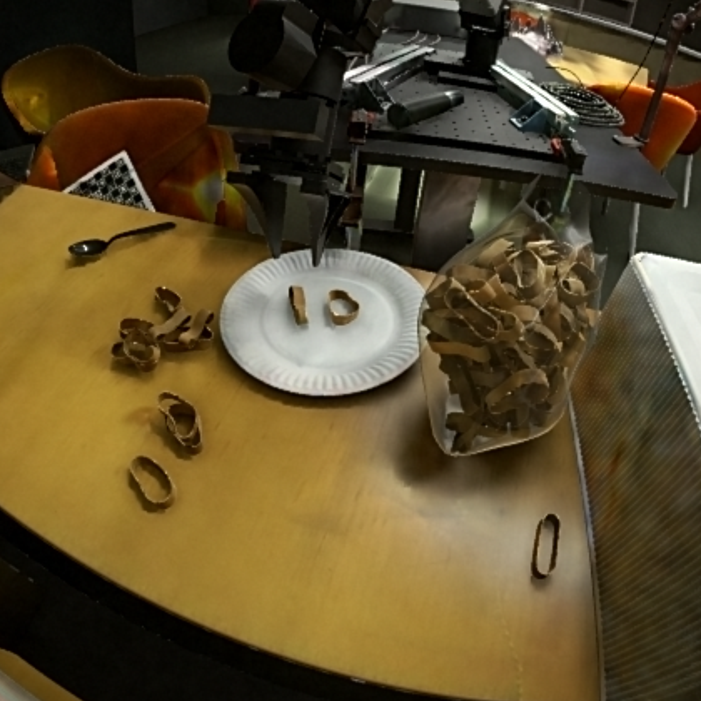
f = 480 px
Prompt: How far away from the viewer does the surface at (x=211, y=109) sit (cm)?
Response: approx. 32.0 centimeters

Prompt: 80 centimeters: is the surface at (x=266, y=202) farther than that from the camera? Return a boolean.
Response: false

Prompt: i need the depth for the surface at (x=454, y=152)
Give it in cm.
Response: approx. 52.9 centimeters

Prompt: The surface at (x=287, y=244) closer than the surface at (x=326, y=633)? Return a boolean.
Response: false

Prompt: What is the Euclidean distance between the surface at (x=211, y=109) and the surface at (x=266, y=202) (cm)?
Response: approx. 11.7 centimeters

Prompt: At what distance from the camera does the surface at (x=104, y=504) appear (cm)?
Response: approx. 35.0 centimeters

